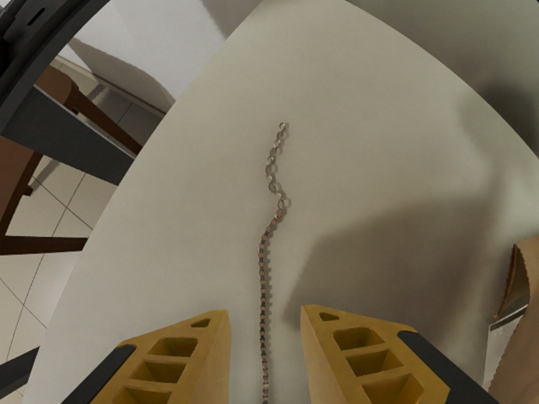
Operator: Determine the left-right offset of the spot at (174, 182) from the fingertips. (Unit: inches)
Robot: 1.5 inches left.
Operator: How far should the fingers shift up or down, in the wrist frame, to be in line with the beaded bracelet? (Unit: inches)
Robot: 1.1 inches down.
Operator: Tell me which way, left or right, the TCP should go for the spot at (413, 239).
Robot: Right.
Operator: How far is the beaded bracelet in front of your fingers, counting only the gripper's forward direction? (Unit: inches)
Robot: 0.6 inches.
Operator: My camera shows the spot at (174, 182); should I move up or down in this frame to point straight at it?
Robot: Up.
